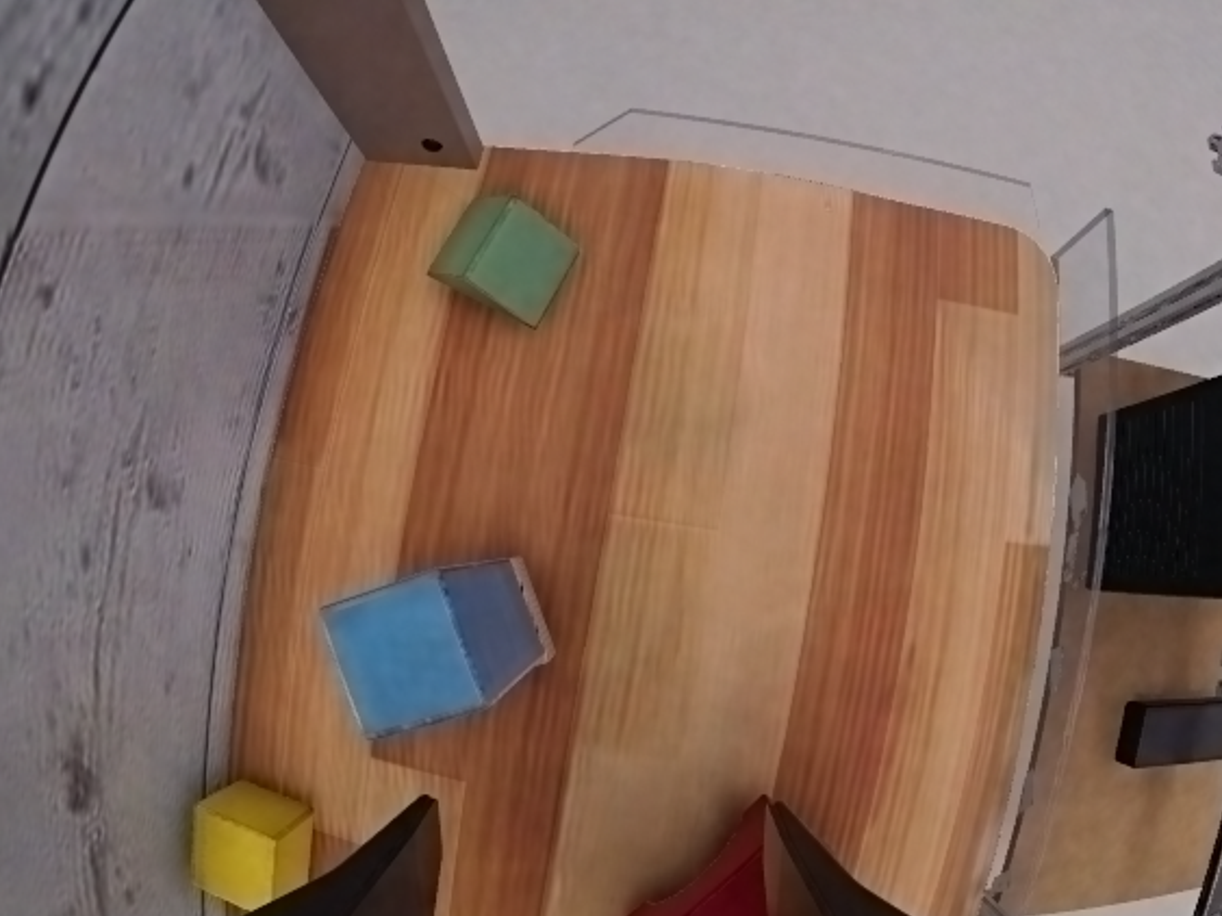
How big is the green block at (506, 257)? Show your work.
Physical size ≈ 3.1 cm
Edges: (481, 301), (534, 210)
Size in the image = √((534 - 481)² + (301 - 210)²) = 105 px
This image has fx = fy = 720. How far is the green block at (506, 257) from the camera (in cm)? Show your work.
Distance from the camera = focal length · physical size / size in the image = 720 · 3.1 / 105 = 21.3 cm
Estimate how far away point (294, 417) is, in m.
0.21
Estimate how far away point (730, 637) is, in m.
0.19
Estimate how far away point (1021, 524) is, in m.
0.20
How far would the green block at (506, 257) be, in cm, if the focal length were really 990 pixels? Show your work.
Distance from the camera = focal length · physical size / size in the image = 990 · 3.1 / 105 = 29.2 cm
